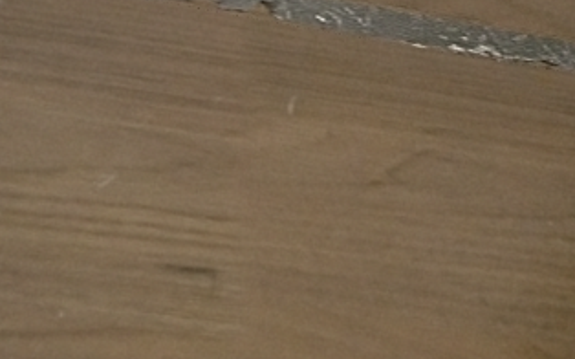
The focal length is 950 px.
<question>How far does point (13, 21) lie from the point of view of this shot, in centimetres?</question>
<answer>Somewhere near 39.4 centimetres.</answer>
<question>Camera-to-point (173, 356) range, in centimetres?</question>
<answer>34.9 centimetres from the camera.</answer>
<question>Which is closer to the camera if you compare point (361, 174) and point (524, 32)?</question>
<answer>Point (361, 174) sits closer.</answer>
